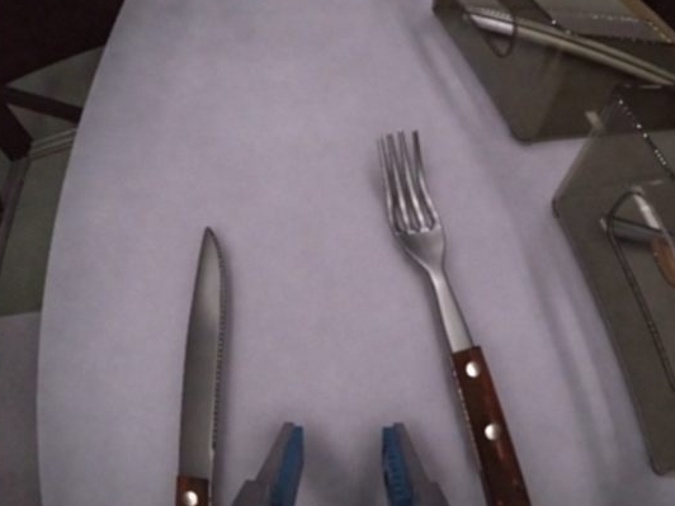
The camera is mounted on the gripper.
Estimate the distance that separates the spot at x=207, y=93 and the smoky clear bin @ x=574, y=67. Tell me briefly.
Just about 208 mm.
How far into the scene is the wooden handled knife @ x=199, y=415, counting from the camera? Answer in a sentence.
It's 148 mm away.
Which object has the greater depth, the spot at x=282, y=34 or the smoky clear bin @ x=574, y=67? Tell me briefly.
The spot at x=282, y=34, by depth.
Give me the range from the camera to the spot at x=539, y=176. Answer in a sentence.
I'd say 204 mm.
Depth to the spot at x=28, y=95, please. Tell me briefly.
Approximately 994 mm.
